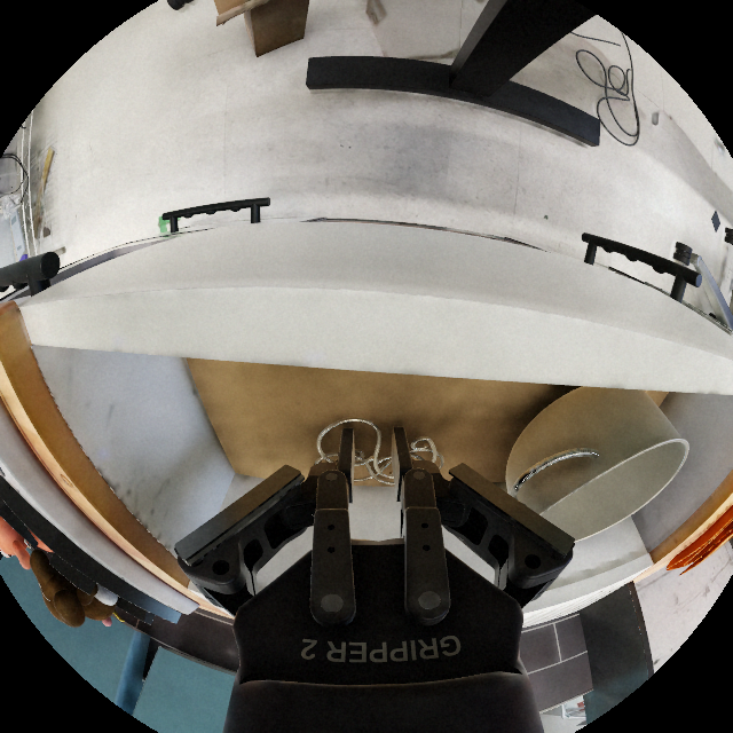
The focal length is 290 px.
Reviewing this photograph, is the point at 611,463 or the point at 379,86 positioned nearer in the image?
the point at 611,463

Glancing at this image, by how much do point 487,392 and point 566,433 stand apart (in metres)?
0.047

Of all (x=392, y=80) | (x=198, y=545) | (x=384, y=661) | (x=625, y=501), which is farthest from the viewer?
(x=392, y=80)

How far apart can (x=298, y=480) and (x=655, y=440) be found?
6.14 inches

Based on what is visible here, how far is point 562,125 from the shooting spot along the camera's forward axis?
337 millimetres

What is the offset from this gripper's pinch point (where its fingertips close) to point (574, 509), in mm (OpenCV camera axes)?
(151, 65, 1)

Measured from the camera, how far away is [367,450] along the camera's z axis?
168mm

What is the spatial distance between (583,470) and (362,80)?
616mm

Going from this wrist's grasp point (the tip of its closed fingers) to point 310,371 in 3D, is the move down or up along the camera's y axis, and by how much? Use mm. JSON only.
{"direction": "up", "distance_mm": 39}

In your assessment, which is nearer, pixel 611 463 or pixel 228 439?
pixel 611 463

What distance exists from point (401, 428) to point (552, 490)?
0.083m

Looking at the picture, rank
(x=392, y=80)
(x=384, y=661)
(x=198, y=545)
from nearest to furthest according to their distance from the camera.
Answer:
1. (x=384, y=661)
2. (x=198, y=545)
3. (x=392, y=80)

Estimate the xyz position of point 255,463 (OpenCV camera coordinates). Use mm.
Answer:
(-75, 65, 179)

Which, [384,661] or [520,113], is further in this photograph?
[520,113]

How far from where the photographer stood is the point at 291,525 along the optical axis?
0.106 m

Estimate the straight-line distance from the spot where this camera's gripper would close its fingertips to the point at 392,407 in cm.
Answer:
2.6

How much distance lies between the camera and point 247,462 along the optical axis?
0.588 feet

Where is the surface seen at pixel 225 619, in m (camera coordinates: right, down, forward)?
(-0.126, 0.226, 0.167)

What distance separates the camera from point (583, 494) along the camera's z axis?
0.533 ft

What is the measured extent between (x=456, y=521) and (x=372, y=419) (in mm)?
68

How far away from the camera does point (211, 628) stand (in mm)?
156

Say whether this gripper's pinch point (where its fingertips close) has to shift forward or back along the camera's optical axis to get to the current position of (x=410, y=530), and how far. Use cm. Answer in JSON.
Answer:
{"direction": "back", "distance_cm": 7.7}

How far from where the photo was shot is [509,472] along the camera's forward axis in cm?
14.6

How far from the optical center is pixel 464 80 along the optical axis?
0.961 ft

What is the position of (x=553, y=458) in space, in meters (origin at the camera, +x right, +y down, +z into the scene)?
(0.074, 0.037, 0.095)

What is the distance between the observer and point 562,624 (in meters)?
0.155

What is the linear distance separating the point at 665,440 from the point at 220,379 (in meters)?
0.215
